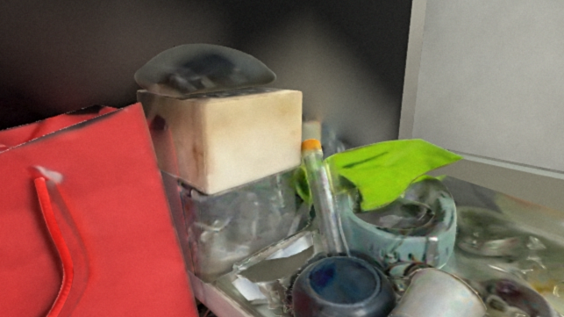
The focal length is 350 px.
(1) From the camera, how far is the dark round container seen at (323,301)?
A: 16.6 centimeters B: 10.9 centimeters C: 4.8 centimeters D: 7.2 centimeters
Solution: A
(2) Tell me the distance from the camera to the dark grey dome seen at (166,74).
A: 19.4 centimeters B: 56.1 centimeters C: 27.6 centimeters D: 39.4 centimeters
Solution: A
(3) In the real world, how long is the dark grey dome seen at (166,74)?
A: 4.7 centimeters B: 7.7 centimeters C: 2.9 centimeters D: 1.8 centimeters
Solution: B
(4) How far back from the lens is the clear tube seen at (321,201)?
A: 6.4 centimeters B: 22.5 centimeters C: 12.0 centimeters D: 42.3 centimeters
Solution: B
